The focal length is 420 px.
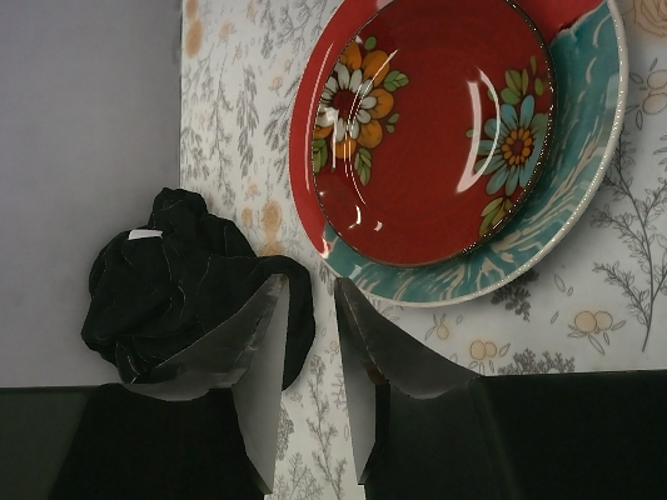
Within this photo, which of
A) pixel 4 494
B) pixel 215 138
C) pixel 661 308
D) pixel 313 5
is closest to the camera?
pixel 4 494

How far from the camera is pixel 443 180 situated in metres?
0.243

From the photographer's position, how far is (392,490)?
0.072 meters

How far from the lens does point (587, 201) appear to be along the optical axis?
0.605 ft

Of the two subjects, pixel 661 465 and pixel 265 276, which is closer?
pixel 661 465

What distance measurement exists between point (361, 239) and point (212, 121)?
0.886 feet

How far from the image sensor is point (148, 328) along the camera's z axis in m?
0.413

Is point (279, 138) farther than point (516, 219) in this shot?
Yes

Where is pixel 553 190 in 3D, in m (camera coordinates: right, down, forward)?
(0.105, -0.028, 0.201)

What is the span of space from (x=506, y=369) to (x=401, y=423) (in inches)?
7.91

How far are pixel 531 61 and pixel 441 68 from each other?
0.056m

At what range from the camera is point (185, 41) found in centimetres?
49.6

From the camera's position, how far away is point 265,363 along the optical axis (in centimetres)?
9.4

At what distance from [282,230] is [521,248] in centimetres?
21.5

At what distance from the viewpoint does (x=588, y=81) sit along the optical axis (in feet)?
0.624

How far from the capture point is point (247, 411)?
0.237ft

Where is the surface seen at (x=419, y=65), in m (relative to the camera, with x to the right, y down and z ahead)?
(0.052, -0.111, 0.255)
